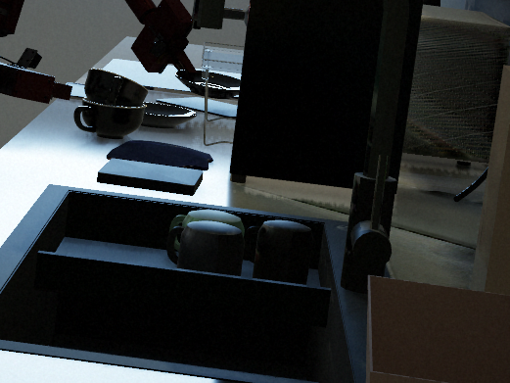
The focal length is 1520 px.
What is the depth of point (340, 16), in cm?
220.5
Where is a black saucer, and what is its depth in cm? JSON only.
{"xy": [167, 114], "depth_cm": 277.2}
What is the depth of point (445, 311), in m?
1.27
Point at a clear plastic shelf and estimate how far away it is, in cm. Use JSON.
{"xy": [211, 62], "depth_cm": 252.8}
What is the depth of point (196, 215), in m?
1.95
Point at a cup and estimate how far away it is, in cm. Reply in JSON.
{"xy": [107, 82], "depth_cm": 248.3}
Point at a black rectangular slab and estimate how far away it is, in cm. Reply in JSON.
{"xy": [187, 184], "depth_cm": 211.2}
